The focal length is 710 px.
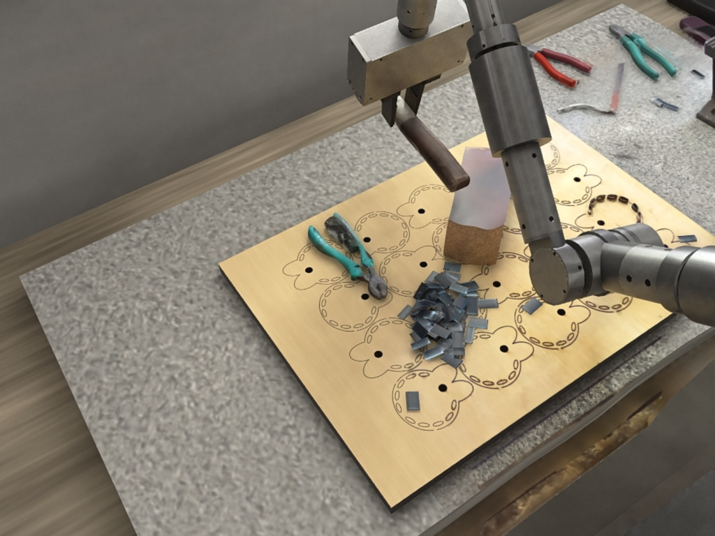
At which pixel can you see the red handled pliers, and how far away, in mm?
(534, 51), 1294 mm

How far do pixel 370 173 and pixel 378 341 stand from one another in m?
0.330

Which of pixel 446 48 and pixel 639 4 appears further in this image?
pixel 639 4

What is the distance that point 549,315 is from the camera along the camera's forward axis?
0.911 meters

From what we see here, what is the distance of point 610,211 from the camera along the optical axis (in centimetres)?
102.4

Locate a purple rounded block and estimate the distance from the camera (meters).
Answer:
[698,29], 1.356 meters

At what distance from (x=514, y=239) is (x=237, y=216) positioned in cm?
40.9

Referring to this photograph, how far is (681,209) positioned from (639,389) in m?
0.304

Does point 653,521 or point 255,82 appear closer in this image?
point 255,82

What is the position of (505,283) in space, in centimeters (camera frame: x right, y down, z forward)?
(19.6, 2.0, 94.8)

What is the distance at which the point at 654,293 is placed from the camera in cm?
61.9

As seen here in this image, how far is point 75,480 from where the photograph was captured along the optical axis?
33.49 inches

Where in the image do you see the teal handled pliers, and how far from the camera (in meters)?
[336,223], 1.017 meters

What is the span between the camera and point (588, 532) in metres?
1.717

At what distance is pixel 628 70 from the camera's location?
1.268 meters

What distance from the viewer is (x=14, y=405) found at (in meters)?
0.919

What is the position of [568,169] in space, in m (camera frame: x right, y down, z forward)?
(0.321, -0.150, 1.084)

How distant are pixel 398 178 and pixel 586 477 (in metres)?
1.109

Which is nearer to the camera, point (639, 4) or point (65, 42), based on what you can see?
point (65, 42)

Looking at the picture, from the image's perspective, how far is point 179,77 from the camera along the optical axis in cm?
122.1
